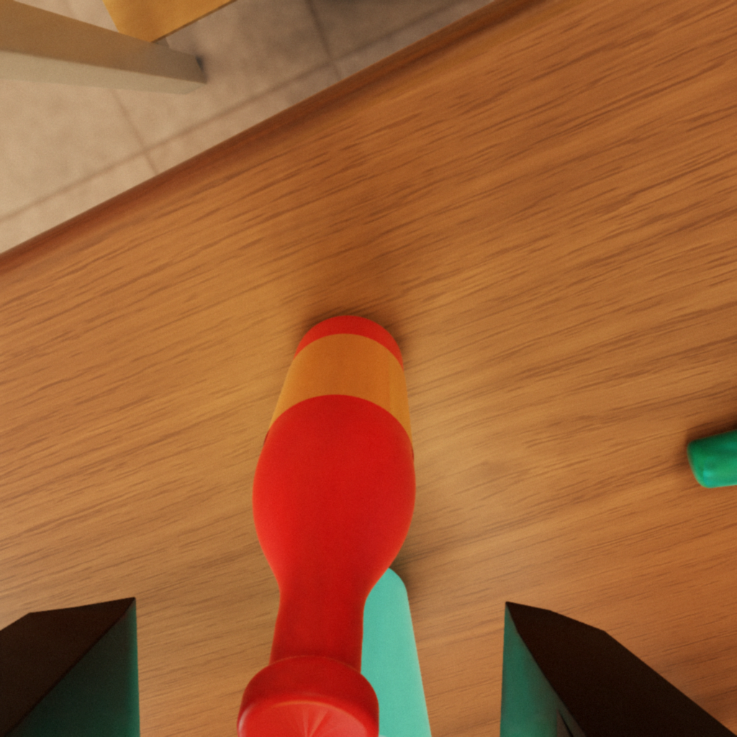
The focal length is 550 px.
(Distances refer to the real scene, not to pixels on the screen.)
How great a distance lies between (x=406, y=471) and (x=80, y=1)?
88.1 centimetres

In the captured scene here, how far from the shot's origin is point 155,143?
2.587 ft

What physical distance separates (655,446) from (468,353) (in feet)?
0.23

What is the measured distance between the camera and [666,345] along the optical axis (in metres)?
0.16

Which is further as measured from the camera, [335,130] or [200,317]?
[200,317]

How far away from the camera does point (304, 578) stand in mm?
79

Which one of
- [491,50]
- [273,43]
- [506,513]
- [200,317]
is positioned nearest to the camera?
[491,50]

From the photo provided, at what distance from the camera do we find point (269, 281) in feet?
0.50

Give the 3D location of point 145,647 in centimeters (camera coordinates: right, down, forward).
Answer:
(-8.8, 11.1, 21.7)

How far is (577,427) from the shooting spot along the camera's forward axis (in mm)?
171

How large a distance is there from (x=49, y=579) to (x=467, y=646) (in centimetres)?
16.0

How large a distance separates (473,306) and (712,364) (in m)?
0.07

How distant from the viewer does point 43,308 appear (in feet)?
0.51

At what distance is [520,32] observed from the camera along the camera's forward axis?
12.6 centimetres

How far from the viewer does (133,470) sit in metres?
0.18

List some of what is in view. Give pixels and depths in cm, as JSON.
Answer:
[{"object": "red ketchup bottle", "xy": [363, 499], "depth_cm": 9.0}]

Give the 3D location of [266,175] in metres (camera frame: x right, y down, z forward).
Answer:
(-0.026, -0.050, 0.140)

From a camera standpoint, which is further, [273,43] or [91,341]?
[273,43]
